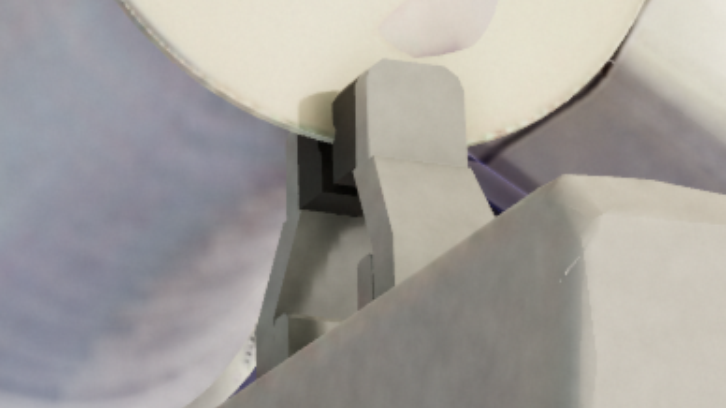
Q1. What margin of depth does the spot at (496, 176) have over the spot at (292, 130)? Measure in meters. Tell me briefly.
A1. The spot at (496, 176) is farther from the camera than the spot at (292, 130) by 0.22 m.

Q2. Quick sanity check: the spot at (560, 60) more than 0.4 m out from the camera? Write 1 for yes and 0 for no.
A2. 1

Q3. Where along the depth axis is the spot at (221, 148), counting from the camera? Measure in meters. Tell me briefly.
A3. In camera coordinates, the spot at (221, 148) has a depth of 0.68 m.

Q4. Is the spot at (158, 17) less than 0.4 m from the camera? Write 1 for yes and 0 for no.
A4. 0

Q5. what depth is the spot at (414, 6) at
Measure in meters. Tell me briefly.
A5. The spot at (414, 6) appears at a camera distance of 0.65 m.

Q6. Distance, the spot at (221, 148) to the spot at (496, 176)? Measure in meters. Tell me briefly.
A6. From the spot at (221, 148) to the spot at (496, 176) it is 0.18 m.

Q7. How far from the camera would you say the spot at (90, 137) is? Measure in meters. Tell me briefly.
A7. In this image, the depth of the spot at (90, 137) is roughly 0.70 m.

